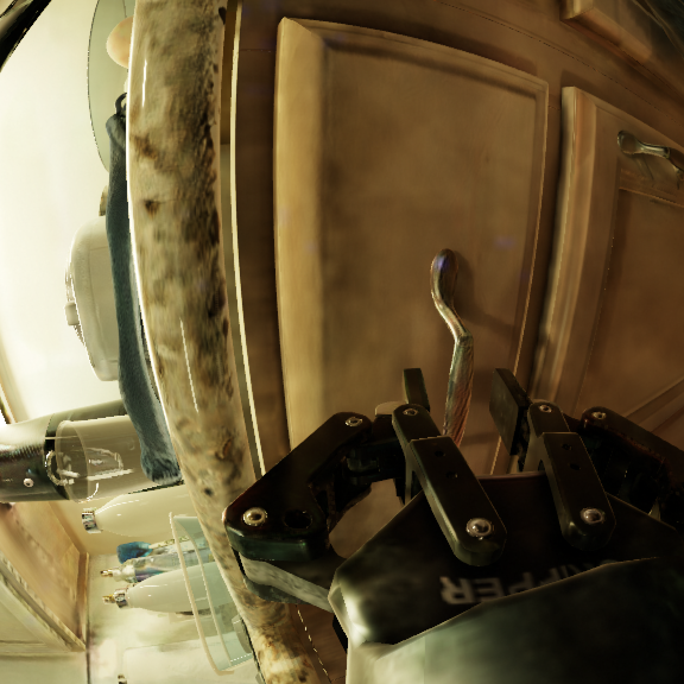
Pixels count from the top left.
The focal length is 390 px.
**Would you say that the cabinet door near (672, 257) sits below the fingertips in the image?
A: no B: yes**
A: no

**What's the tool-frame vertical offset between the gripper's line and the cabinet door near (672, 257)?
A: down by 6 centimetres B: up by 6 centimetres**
B: up by 6 centimetres

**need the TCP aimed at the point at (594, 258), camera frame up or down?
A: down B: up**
B: up

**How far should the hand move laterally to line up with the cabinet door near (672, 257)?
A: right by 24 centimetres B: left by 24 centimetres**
A: right by 24 centimetres

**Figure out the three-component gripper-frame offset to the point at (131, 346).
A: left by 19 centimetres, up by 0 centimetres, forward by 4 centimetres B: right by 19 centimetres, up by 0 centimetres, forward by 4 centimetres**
A: left by 19 centimetres, up by 0 centimetres, forward by 4 centimetres

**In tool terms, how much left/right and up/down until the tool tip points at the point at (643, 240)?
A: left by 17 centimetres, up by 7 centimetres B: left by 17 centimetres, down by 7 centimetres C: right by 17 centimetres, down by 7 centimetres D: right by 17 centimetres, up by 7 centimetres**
D: right by 17 centimetres, up by 7 centimetres

